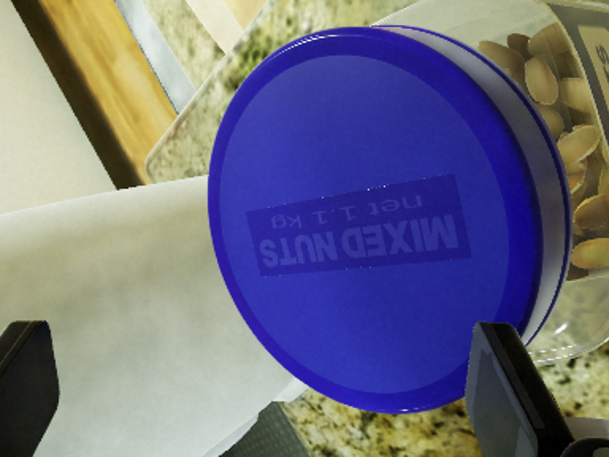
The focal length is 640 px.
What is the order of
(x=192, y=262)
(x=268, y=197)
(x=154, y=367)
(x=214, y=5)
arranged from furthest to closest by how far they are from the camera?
1. (x=214, y=5)
2. (x=192, y=262)
3. (x=154, y=367)
4. (x=268, y=197)

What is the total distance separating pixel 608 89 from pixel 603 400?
7.36 inches

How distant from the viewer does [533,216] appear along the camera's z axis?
0.15 meters

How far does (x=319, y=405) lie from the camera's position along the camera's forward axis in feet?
1.46

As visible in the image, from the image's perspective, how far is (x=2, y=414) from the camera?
108mm

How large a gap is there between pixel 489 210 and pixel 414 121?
29mm

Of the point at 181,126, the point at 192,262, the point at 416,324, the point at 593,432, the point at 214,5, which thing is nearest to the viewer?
the point at 593,432

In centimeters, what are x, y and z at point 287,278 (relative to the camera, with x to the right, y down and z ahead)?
(-0.5, 1.6, 20.0)

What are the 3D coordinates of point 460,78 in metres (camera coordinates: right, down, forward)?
(0.037, -0.036, 0.152)

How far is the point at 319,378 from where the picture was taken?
0.20 m

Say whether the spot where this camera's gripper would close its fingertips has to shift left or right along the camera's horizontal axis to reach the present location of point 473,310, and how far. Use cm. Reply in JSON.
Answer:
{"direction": "right", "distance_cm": 5.2}

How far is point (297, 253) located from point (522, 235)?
7.0 cm

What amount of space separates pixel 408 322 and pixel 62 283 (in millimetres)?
163

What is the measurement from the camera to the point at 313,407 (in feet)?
1.47

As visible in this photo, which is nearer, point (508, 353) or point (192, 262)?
point (508, 353)

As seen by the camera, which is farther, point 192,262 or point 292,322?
point 192,262

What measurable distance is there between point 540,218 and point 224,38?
44.2 cm

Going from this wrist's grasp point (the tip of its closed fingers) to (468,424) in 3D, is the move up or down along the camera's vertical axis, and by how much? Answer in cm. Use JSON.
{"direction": "down", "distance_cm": 9.3}

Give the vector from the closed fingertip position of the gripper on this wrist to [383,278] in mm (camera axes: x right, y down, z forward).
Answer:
(31, -8, 33)

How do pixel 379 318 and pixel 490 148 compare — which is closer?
pixel 490 148

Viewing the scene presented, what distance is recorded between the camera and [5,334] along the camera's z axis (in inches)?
4.74

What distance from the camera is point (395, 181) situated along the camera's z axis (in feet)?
0.55

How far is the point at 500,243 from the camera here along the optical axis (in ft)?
0.51

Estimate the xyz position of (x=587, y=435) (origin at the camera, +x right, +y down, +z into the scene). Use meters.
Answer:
(0.044, 0.032, 0.100)

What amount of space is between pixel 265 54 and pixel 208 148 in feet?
0.28

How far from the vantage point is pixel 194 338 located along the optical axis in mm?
318

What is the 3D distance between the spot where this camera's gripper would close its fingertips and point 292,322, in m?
0.06
